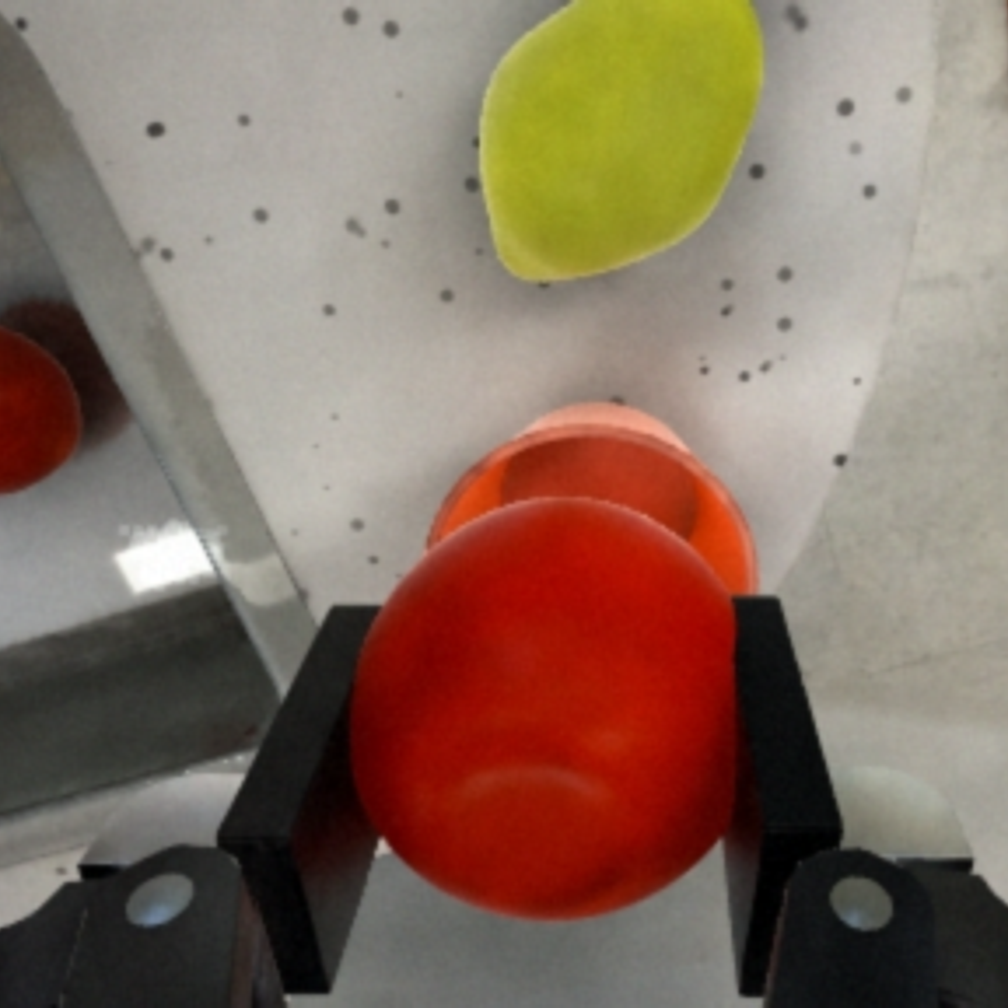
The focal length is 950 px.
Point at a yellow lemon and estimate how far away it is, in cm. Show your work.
Position in the image: (628, 141)
Opposite edges: (480, 141), (745, 141)
Size in the image = 745 - 480 = 265 px
True size ≈ 4.2 cm
Depth = focal length × true size / size in the image = 950 × 4.2 / 265 = 15.1 cm
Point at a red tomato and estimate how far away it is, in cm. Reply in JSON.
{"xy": [617, 712], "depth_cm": 8.5}
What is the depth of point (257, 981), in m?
0.07
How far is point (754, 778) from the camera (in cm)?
8.4
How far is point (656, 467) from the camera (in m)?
0.20
